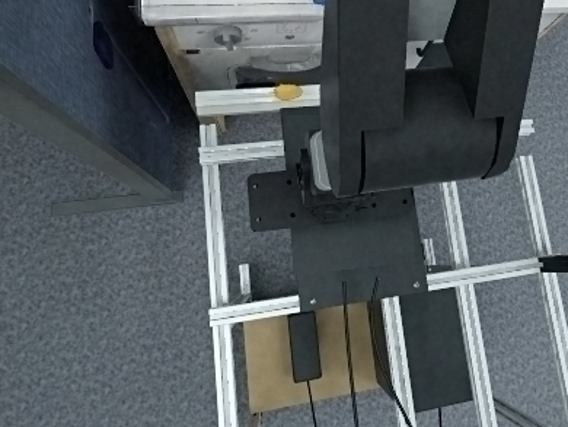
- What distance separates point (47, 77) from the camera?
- approximately 0.58 m
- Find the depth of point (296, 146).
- approximately 0.64 m
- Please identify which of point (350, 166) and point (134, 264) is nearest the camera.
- point (350, 166)
